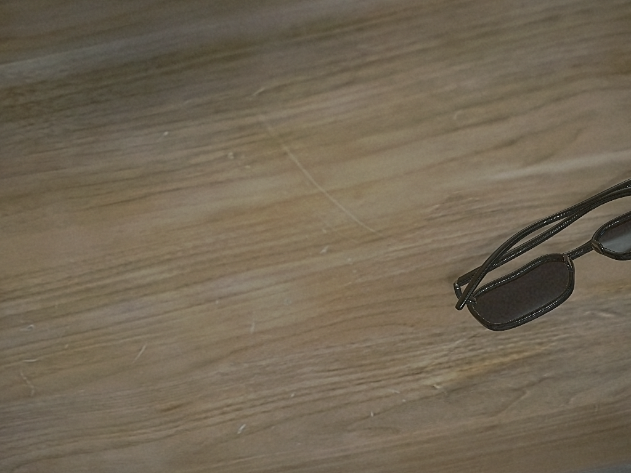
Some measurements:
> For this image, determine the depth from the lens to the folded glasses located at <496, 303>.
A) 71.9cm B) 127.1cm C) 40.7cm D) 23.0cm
C
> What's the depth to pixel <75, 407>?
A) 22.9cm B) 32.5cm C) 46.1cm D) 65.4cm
C
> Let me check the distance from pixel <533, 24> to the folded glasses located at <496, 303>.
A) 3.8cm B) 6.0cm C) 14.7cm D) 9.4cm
C
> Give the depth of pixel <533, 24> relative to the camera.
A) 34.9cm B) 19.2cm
A
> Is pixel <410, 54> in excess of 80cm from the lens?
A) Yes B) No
B
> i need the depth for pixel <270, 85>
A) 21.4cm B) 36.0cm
B
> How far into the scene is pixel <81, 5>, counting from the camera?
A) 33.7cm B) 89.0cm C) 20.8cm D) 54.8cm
A
